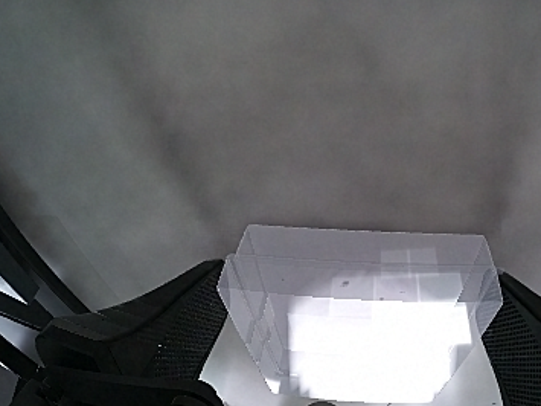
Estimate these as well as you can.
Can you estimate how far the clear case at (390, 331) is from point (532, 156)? ~7.3 centimetres
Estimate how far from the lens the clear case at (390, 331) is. ~10.3 centimetres
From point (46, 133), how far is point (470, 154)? ~15.9 centimetres
